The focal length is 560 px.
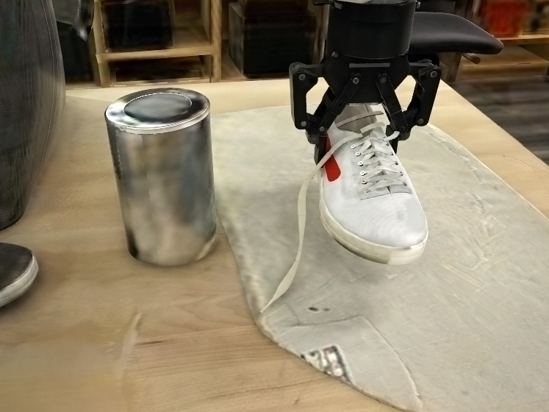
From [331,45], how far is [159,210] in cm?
21.8

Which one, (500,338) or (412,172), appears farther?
(412,172)

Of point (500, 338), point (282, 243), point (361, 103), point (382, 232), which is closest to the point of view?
point (382, 232)

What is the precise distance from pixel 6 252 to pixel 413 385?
1.217 ft

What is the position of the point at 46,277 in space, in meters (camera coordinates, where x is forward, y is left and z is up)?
(0.535, 0.222, -0.070)

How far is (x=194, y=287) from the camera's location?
21.05 inches

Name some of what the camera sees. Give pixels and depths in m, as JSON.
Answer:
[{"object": "silver metal cylinder", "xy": [167, 192], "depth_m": 0.507}]

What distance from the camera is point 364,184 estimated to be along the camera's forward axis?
0.515 metres

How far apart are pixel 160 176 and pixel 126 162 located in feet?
0.110

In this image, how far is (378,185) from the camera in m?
0.507

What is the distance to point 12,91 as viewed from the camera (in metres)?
0.528

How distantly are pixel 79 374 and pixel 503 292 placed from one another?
15.43 inches

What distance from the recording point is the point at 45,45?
56.6cm

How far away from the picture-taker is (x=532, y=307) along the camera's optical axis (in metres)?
0.531

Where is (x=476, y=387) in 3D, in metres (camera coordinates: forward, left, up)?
(0.452, -0.158, -0.142)

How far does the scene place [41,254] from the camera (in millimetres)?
564

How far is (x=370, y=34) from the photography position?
0.472m

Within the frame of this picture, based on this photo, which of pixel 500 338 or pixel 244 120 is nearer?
pixel 500 338
